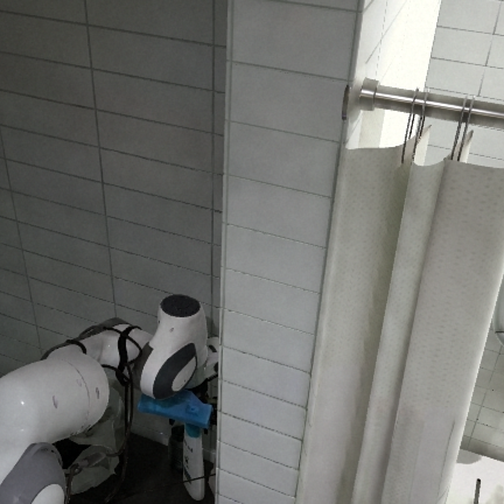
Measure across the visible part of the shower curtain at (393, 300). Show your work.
True size ≈ 20.9 cm
Opposite edges: (323, 288), (492, 317)
Size in the image = √((492 − 323)² + (317 − 288)²) = 171 px
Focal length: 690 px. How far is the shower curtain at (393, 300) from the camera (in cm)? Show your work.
Distance = focal length × true size ÷ size in the image = 690 × 20.9 ÷ 171 = 84.3 cm
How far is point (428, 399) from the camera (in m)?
0.926
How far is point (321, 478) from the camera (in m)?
1.103
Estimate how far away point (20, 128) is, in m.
1.324
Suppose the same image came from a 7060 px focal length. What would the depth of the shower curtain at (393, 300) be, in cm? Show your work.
Distance = focal length × true size ÷ size in the image = 7060 × 20.9 ÷ 171 = 862.9 cm
